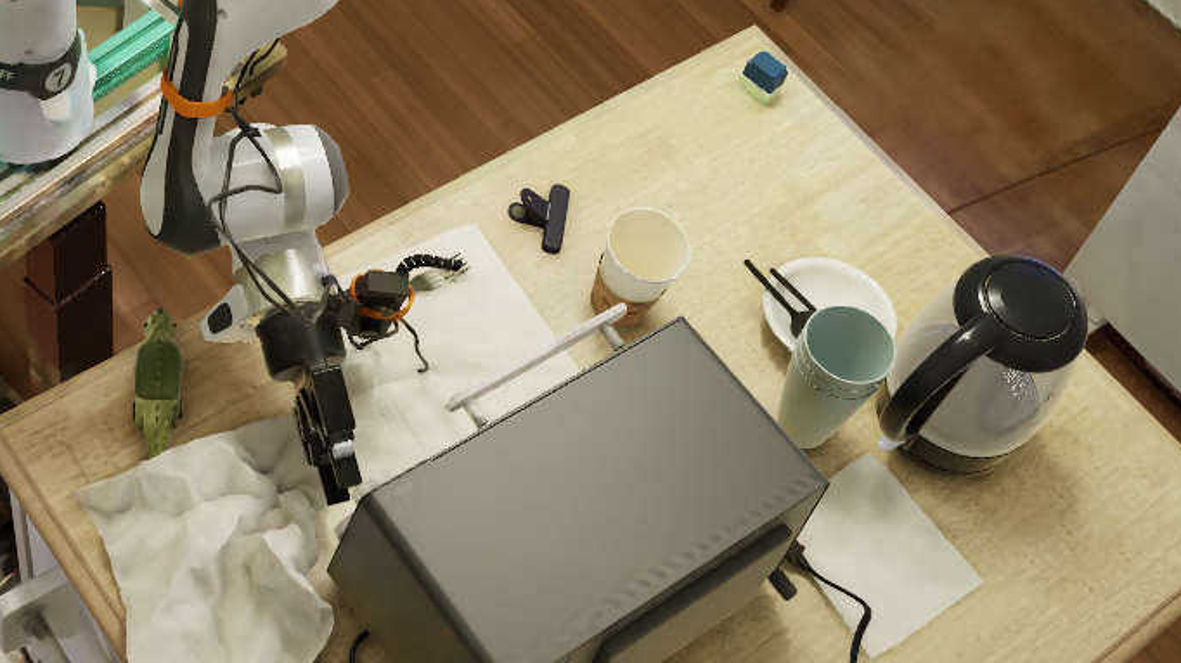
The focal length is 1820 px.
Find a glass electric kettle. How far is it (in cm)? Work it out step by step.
Position in the image: (963, 409)
Edge pixels: (931, 464), (1035, 258)
Size in the image = sqrt((1035 - 931)^2 + (464 - 258)^2) = 231 px
Actual size: about 23.6 cm
Distance from the camera = focal length * actual size / size in the image = 1820 * 23.6 / 231 = 185.9 cm
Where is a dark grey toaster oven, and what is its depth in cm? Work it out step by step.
Position in the image: (600, 554)
Edge pixels: (372, 635), (770, 415)
Size in the image = sqrt((770 - 372)^2 + (635 - 415)^2) = 455 px
Actual size: about 39.7 cm
Distance from the camera = focal length * actual size / size in the image = 1820 * 39.7 / 455 = 158.8 cm
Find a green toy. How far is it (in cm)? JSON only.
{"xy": [154, 402], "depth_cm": 170.5}
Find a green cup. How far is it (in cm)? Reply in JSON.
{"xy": [813, 411], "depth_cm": 175.5}
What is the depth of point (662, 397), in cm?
160.2
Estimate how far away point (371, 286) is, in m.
1.650
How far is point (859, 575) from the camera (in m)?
1.753
